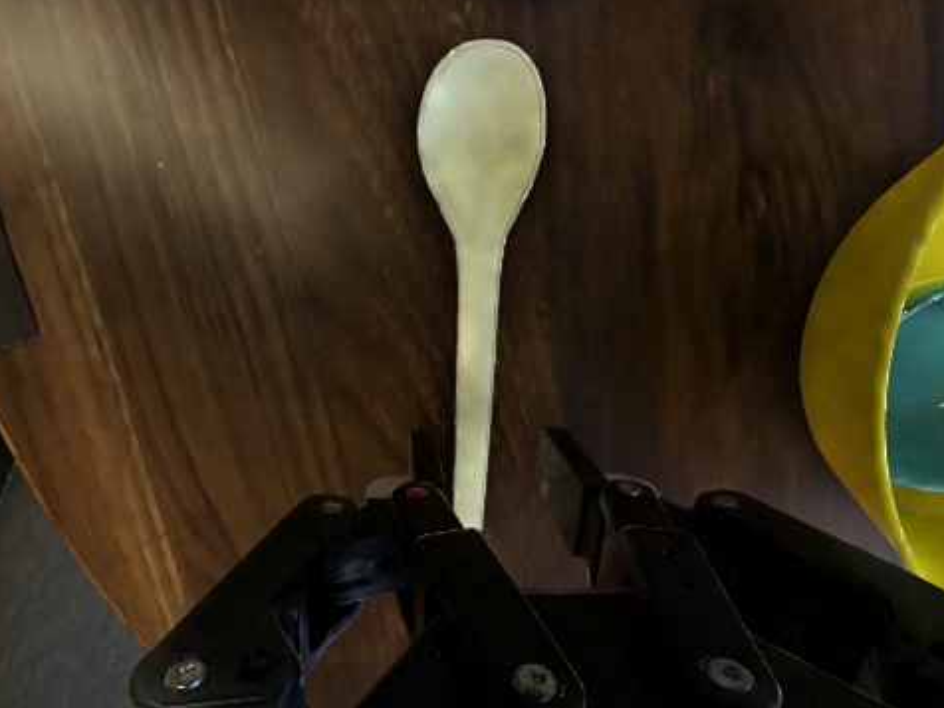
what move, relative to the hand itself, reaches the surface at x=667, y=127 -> 57 mm right, then 93 mm up, then 35 mm forward
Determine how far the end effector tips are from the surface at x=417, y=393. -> 31 mm
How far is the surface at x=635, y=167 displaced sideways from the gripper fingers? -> 48 mm right
